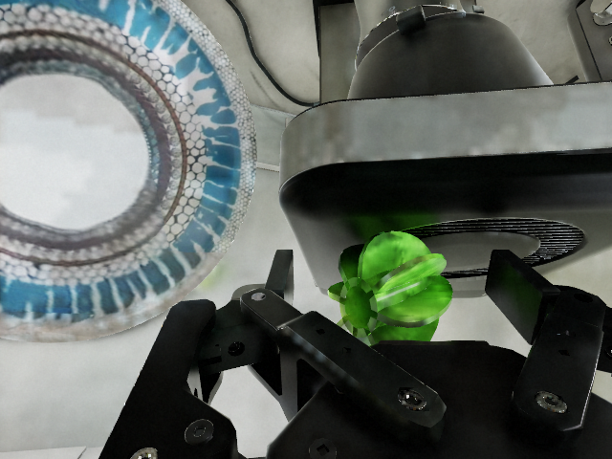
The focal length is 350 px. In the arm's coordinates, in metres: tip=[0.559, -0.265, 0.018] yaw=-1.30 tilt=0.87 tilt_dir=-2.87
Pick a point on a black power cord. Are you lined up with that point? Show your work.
Black power cord: pixel (249, 44)
Going straight down, the gripper lands at: (381, 231)
Error right in the picture ≈ -0.118 m
Error up in the picture ≈ -0.190 m, ignoring height (the point only appears above the landing spot because of the viewpoint)
Picture right, in the arm's axes = (cos(yaw), sin(yaw)) = (cos(-1.30), sin(-1.30)) = (0.267, -0.964)
Picture up, in the arm's axes = (-sin(yaw), cos(yaw)) = (0.964, 0.267)
Move = error right × picture right + error up × picture up = -0.118 × (0.267, -0.964) + (-0.190) × (0.964, 0.267) = (-0.215, 0.063) m
New position = tip + move = (0.559, -0.265) + (-0.215, 0.063) = (0.344, -0.202) m
Length of the move = √((-0.215)² + 0.063²) = 0.224 m
Lined up (within 0.02 m)? 0.224 ≥ 0.02, so no
